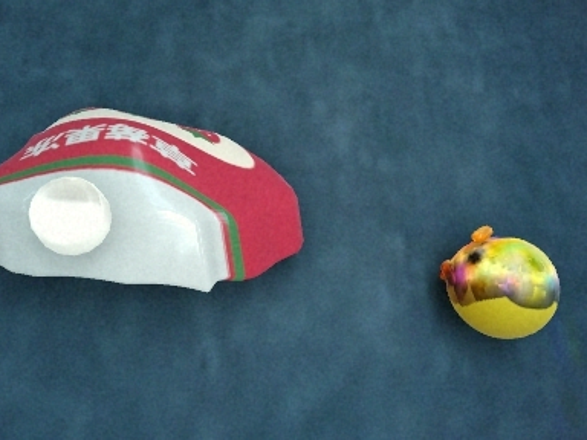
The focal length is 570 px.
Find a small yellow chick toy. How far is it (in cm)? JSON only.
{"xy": [488, 281], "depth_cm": 18.4}
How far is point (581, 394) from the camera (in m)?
0.21
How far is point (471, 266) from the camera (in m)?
0.19
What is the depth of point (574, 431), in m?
0.20
